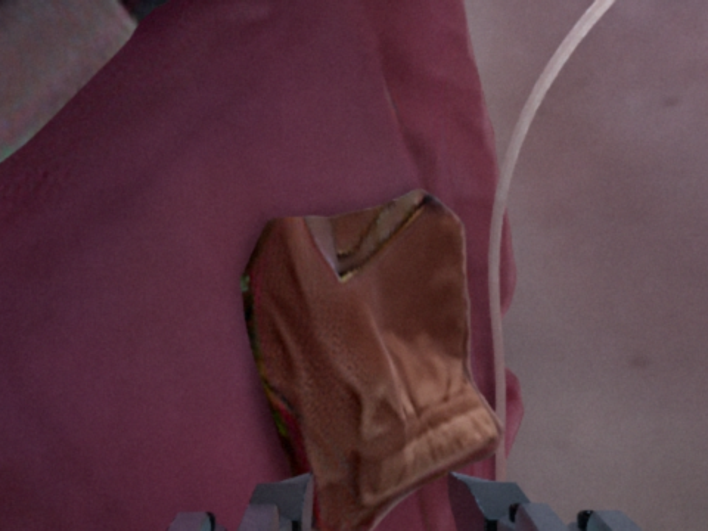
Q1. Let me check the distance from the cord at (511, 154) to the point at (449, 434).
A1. Around 142 millimeters

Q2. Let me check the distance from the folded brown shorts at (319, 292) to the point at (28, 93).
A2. Around 172 millimeters

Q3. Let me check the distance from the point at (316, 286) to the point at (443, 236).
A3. Around 121 millimeters

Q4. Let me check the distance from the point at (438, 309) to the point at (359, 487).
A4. Around 119 millimeters

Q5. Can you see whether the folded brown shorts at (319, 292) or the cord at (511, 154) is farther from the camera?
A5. The cord

